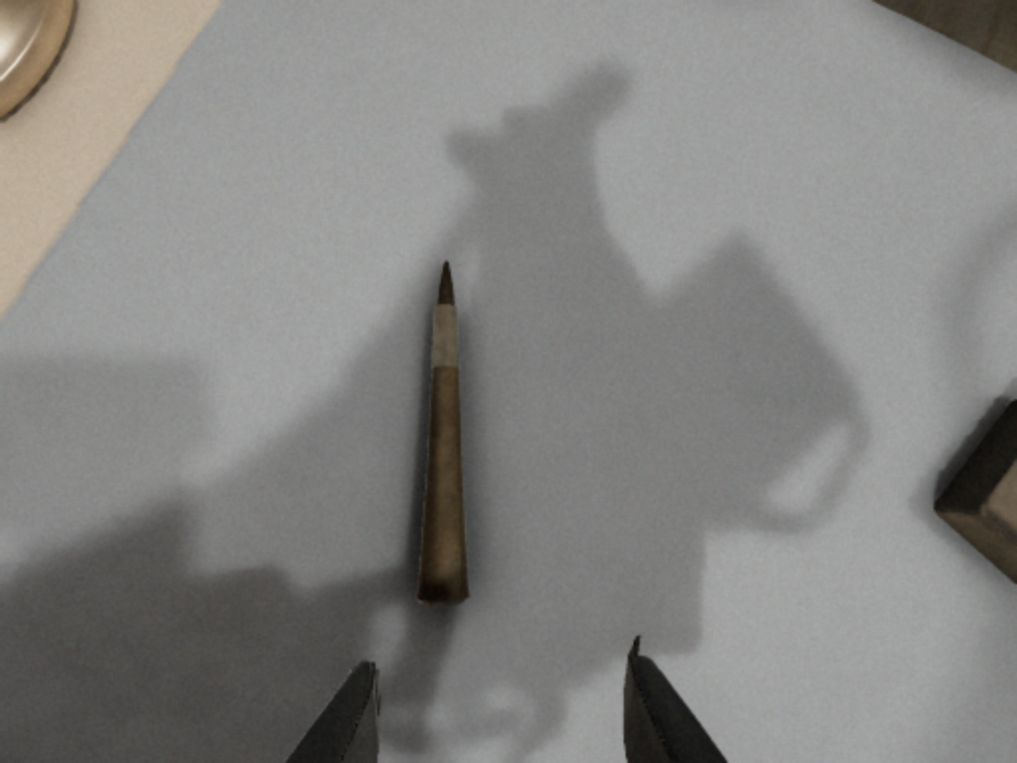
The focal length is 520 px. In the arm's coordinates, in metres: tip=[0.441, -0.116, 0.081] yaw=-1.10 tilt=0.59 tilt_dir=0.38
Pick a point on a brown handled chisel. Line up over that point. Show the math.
Brown handled chisel: at (447, 485)
Spot straight below the gripper: (491, 600)
Offset right in the picture ≈ -0.014 m
Offset up in the picture ≈ 0.034 m
Picture right, in the arm's axes = (cos(yaw), sin(yaw)) = (cos(-1.10), sin(-1.10)) = (0.454, -0.891)
Picture up, in the arm's axes = (-sin(yaw), cos(yaw)) = (0.891, 0.454)
Move = offset right * picture right + offset up * picture up = -0.014 * (0.454, -0.891) + 0.034 * (0.891, 0.454) = (0.024, 0.028) m
Goal = tip + move = (0.441, -0.116) + (0.024, 0.028) = (0.465, -0.088) m
Distance to move = sqrt(0.024^2 + 0.028^2) = 0.037 m
Lined up to begin with (within 0.02 m)? 0.037 >= 0.02, so no
